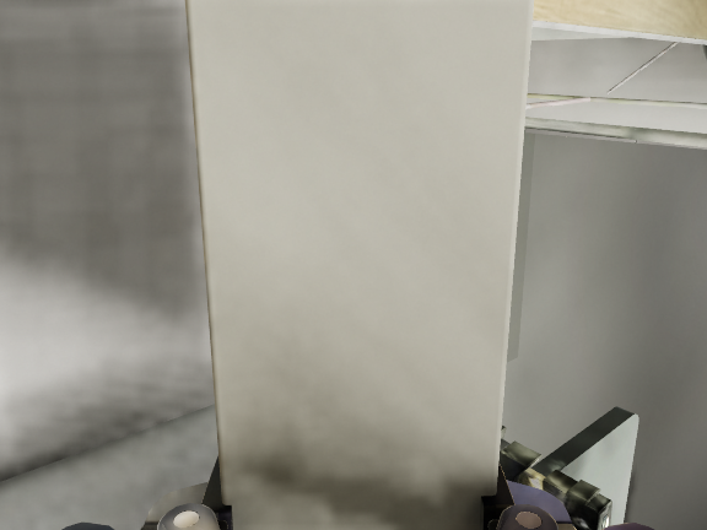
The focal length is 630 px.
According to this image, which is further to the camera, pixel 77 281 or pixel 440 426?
pixel 77 281

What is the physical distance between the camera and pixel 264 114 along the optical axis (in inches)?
4.55

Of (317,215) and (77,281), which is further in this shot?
(77,281)

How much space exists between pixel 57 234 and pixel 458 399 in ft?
0.959

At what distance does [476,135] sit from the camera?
0.388 ft

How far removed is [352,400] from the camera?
0.438 ft

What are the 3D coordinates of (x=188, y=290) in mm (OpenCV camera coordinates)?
(-109, 17, 417)

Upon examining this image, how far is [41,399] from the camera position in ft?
1.210

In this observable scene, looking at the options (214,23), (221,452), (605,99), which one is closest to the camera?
(214,23)

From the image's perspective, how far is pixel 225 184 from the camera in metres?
0.119

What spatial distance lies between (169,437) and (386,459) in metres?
0.308

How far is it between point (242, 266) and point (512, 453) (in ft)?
1.281

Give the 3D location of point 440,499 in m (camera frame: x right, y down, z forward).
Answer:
(0.019, 0.053, 0.142)

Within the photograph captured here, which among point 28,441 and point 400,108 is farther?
point 28,441

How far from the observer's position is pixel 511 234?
0.124 m

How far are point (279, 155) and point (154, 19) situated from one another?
29.0 cm

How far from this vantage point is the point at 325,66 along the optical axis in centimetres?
11.4

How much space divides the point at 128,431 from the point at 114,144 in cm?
18.5

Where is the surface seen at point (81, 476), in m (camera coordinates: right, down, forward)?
(-0.159, 0.124, 0.370)

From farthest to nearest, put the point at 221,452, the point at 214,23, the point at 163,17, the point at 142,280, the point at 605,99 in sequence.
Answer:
the point at 605,99 > the point at 142,280 > the point at 163,17 > the point at 221,452 > the point at 214,23

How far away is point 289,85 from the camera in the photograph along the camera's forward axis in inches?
4.50

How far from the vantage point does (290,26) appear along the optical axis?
0.111 metres

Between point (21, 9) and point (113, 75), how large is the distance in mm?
54
